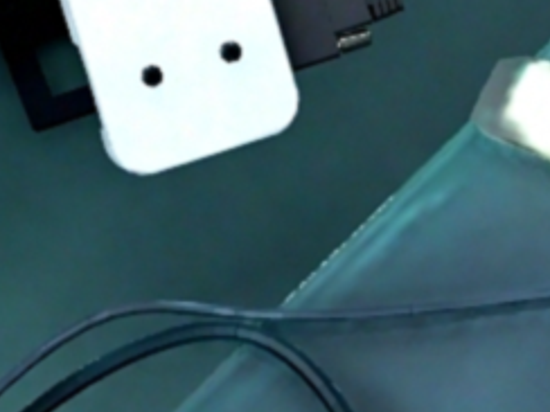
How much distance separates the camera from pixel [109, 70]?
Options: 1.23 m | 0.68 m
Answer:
1.23 m
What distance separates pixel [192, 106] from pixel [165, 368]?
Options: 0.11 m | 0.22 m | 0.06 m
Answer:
0.11 m
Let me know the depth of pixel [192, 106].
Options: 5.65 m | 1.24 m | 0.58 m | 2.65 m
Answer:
1.24 m
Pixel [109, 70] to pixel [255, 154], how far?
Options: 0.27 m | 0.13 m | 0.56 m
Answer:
0.13 m
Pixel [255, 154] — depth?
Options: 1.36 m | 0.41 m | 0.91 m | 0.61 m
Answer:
1.36 m
